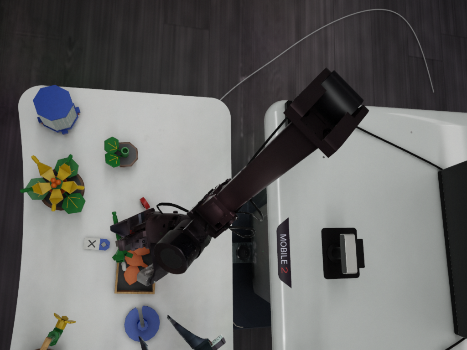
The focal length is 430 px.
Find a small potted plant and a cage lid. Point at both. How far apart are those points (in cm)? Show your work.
Small potted plant: pixel (118, 158), depth ≈ 88.5 cm
Cage lid: pixel (133, 331), depth ≈ 88.3 cm
Offset in the image plane ≈ 35.9 cm
Depth offset = 88.5 − 88.3 = 0.2 cm
Total distance = √(offset in the image plane² + depth offset²) = √(35.9² + 0.2²) = 35.9 cm
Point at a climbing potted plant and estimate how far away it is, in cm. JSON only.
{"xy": [63, 322], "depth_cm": 70.1}
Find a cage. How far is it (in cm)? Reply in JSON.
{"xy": [53, 104], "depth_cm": 83.2}
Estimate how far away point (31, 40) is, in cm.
158.7
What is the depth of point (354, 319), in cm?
92.4
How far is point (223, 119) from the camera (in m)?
1.02
